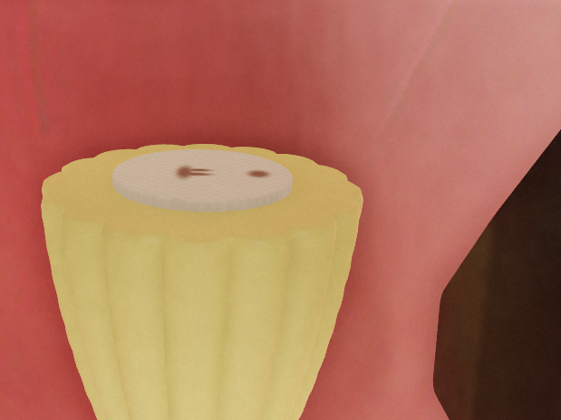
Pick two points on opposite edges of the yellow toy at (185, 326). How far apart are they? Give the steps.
True size: about 2.7 cm
Edges: (58, 301), (325, 354)
Size in pixels = sqrt((325 - 58)^2 + (354 - 301)^2) = 272 px
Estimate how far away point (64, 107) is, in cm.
10.2
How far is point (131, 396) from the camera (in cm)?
8.1
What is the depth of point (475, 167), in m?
0.102
